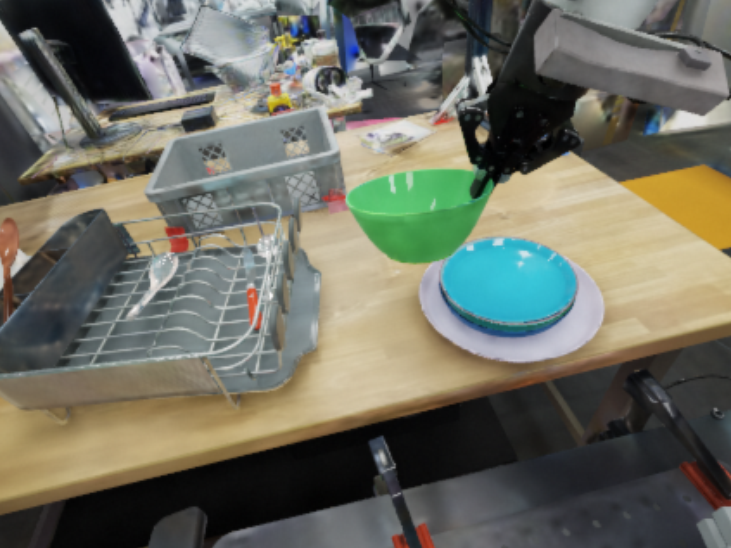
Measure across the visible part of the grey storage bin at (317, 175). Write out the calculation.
Actual size ≈ 38.5 cm
Opposite edges: (145, 195), (340, 152)
Apparent size = √((340 - 145)² + (195 - 152)²) = 200 px
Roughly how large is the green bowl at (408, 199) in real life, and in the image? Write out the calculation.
Actual size ≈ 12.7 cm
Opposite edges: (359, 225), (485, 207)
Apparent size = √((485 - 359)² + (225 - 207)²) = 127 px
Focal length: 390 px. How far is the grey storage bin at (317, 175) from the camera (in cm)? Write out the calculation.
Distance = focal length · actual size / apparent size = 390 · 38.5 / 200 = 75.1 cm
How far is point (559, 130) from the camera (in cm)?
37.2
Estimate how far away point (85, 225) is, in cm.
65.4
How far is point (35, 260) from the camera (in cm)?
56.6
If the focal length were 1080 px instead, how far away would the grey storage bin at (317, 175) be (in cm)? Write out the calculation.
Distance = focal length · actual size / apparent size = 1080 · 38.5 / 200 = 207.9 cm
